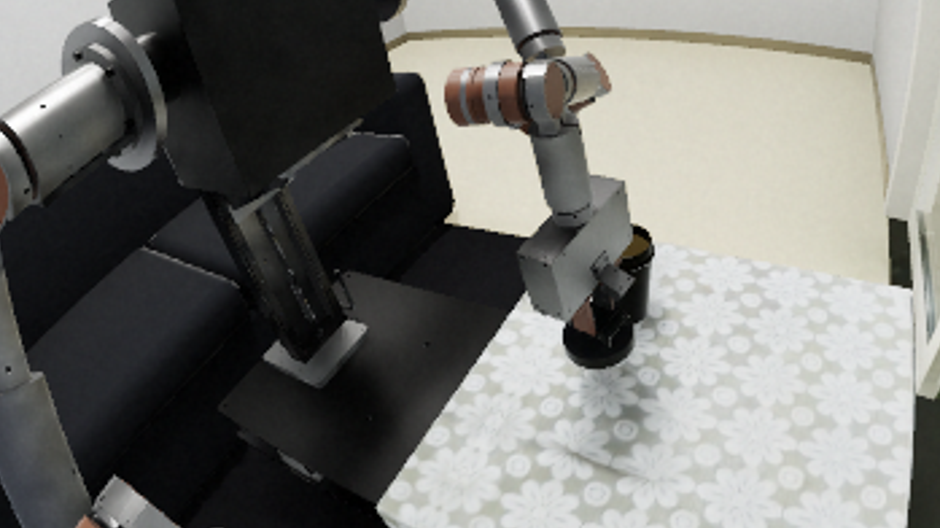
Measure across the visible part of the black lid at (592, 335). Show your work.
True span ≈ 8.8 cm
Opposite edges: (562, 335), (635, 335)
Apparent span = 635 - 562 = 73 px
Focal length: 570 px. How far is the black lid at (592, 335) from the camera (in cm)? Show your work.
Depth = focal length × true span / apparent span = 570 × 8.8 / 73 = 68.7 cm
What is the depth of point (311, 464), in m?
0.899
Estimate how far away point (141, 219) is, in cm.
147.9
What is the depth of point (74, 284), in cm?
128.9
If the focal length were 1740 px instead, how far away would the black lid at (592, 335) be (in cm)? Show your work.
Depth = focal length × true span / apparent span = 1740 × 8.8 / 73 = 209.8 cm
